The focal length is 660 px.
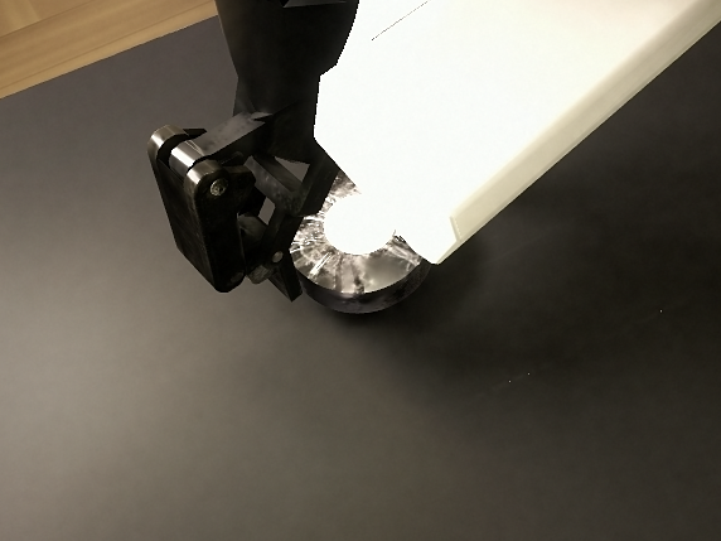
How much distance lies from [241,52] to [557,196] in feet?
0.641

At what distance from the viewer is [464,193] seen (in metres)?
0.110

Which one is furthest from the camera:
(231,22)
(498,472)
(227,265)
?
(498,472)

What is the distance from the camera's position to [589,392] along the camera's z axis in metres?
0.279

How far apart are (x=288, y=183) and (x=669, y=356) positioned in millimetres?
178

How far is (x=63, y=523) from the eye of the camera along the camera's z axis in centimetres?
26.4

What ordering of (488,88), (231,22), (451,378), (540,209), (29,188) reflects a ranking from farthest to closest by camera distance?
(29,188), (540,209), (451,378), (231,22), (488,88)

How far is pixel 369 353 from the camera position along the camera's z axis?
0.294 m

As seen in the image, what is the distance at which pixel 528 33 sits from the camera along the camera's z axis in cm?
12.2

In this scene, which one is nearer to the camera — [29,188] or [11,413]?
[11,413]

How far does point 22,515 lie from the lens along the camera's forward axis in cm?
26.7

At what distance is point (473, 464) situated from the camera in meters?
0.267

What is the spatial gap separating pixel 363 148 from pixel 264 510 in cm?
19.0

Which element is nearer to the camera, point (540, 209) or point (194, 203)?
point (194, 203)

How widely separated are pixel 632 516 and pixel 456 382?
0.082 metres

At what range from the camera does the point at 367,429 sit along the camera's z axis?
0.277m

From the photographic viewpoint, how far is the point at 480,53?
11.9cm

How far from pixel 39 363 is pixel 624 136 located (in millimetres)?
310

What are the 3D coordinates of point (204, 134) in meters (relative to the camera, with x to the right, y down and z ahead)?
(-0.049, -0.042, 0.206)

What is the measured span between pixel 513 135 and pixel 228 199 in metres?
0.113

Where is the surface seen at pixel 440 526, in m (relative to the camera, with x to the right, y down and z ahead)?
(0.031, 0.098, 0.256)

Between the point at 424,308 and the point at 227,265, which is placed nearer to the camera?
the point at 227,265

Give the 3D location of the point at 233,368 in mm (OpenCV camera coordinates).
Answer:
(-56, 44, 295)
